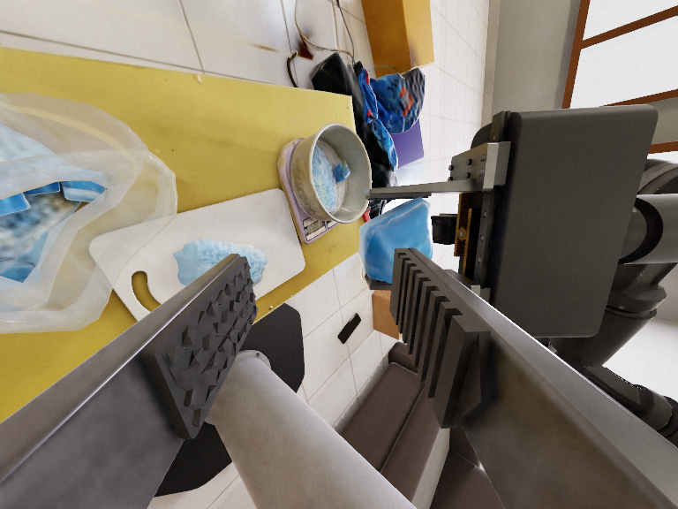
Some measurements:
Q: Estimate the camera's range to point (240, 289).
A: approx. 6.2 centimetres
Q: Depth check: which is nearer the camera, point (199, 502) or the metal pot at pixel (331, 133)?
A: the metal pot at pixel (331, 133)
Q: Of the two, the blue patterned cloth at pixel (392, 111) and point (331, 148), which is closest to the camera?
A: point (331, 148)
